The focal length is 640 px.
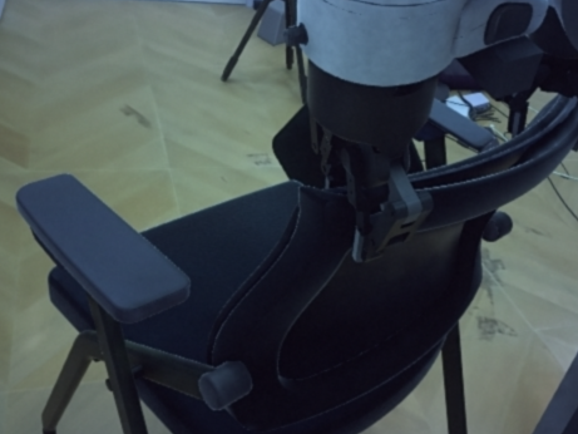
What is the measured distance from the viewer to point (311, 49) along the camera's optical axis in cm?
32.8

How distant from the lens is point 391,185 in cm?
37.8

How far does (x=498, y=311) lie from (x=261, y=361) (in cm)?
118.6

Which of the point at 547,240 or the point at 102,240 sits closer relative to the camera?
the point at 102,240

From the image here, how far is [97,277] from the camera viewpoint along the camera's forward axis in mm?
544

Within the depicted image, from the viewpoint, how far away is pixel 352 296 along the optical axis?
638mm

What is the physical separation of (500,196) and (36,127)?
1859mm

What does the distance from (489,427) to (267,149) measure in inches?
45.97

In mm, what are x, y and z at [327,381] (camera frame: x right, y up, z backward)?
(40, -170, -661)

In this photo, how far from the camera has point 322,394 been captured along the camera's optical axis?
649 millimetres

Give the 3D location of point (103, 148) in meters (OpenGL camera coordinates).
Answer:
(-0.582, 0.214, -2.020)

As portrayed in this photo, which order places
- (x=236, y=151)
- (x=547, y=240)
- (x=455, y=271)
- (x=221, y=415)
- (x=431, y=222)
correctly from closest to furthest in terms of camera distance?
1. (x=431, y=222)
2. (x=221, y=415)
3. (x=455, y=271)
4. (x=547, y=240)
5. (x=236, y=151)

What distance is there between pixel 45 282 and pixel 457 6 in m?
1.384

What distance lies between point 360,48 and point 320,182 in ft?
3.029

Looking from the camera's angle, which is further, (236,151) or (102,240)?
(236,151)

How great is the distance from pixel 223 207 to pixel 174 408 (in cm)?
38.9

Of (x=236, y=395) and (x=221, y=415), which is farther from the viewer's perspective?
(x=221, y=415)

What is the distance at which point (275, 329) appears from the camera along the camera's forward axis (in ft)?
1.834

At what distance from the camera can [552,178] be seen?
226.2 cm

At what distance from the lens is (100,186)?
6.068ft

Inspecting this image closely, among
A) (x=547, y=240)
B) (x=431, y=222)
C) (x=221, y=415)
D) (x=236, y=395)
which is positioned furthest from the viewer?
(x=547, y=240)

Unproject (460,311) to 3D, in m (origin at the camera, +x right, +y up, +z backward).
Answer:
(0.214, -0.118, -0.794)

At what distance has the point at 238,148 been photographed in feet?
7.005
